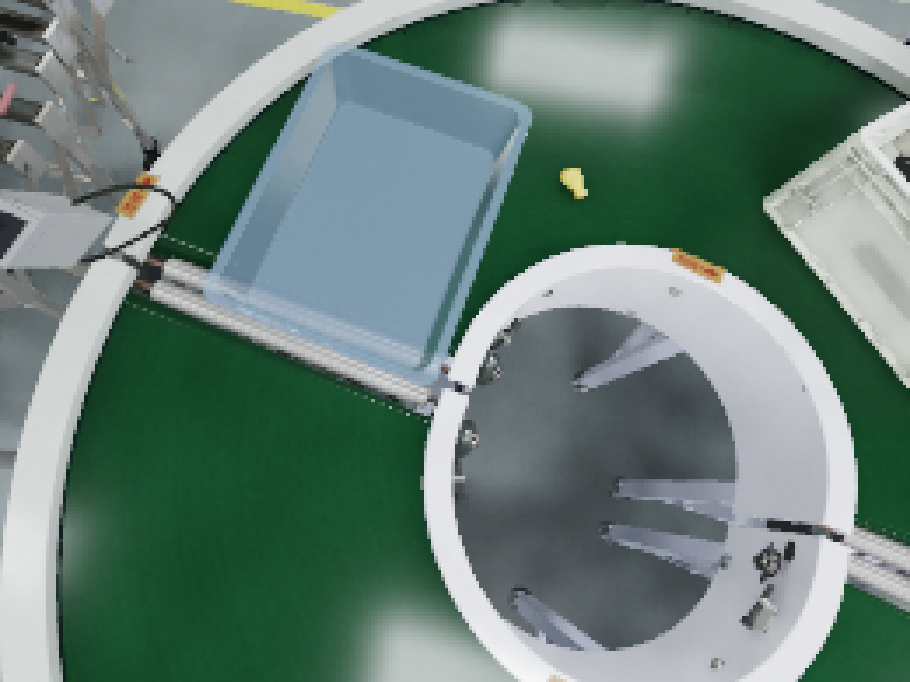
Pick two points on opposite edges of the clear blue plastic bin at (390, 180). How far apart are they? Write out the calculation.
Physical size ≈ 34.6 cm
Opposite edges: (266, 163), (482, 248)
Size in pixels = sqrt((482 - 266)^2 + (248 - 163)^2) = 232 px
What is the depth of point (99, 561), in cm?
87.8
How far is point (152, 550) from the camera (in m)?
0.883
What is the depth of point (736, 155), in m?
1.085
